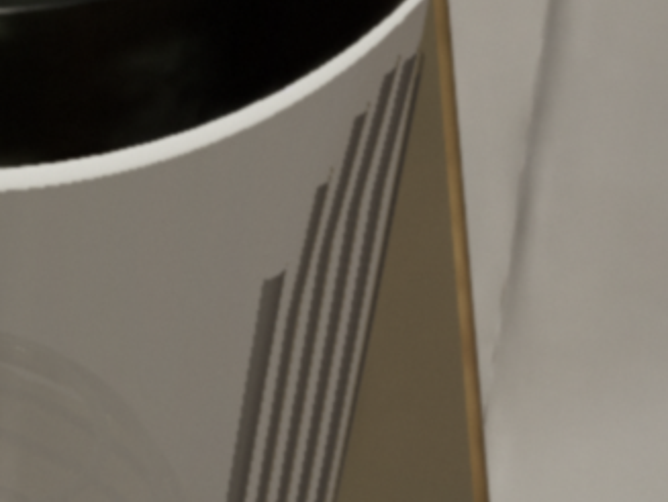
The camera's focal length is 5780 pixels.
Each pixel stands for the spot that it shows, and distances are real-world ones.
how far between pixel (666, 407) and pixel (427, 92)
33.4cm

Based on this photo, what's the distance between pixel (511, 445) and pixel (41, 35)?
57.7cm

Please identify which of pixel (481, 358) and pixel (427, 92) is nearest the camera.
Pixel (427, 92)

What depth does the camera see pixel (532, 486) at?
101.1cm

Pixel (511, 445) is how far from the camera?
100.0cm

